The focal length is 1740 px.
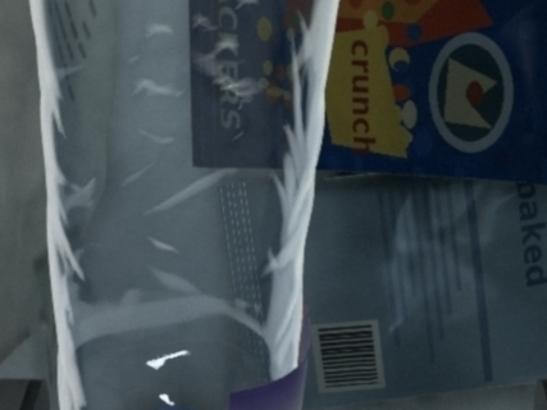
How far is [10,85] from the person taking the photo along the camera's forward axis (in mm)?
417

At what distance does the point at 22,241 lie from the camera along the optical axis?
0.423 metres

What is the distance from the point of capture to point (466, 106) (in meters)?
0.436

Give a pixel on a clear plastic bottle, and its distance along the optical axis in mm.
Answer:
[142,160], 326 mm

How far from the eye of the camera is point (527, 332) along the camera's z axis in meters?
0.468

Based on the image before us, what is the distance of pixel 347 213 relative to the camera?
0.460 m

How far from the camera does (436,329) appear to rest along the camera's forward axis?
0.465 meters

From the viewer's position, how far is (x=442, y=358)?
0.468 m

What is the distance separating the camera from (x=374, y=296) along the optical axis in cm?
46.3
